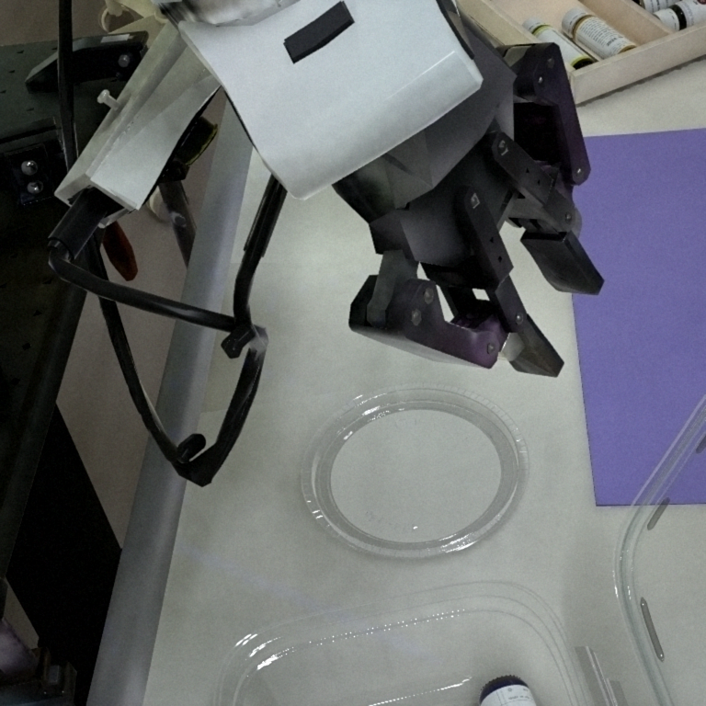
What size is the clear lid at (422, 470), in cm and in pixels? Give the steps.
True size ≈ 12.4 cm
Endpoints: (301, 470), (529, 470)
Size in pixels = 529 - 301 = 228 px
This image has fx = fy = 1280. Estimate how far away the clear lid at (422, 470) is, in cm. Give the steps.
Depth = focal length * true size / size in pixels = 1280 * 12.4 / 228 = 69.6 cm
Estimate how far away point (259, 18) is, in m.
0.367
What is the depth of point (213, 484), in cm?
71.8
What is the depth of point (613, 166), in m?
0.873
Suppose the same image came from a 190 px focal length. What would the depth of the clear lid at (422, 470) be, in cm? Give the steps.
Depth = focal length * true size / size in pixels = 190 * 12.4 / 228 = 10.3 cm
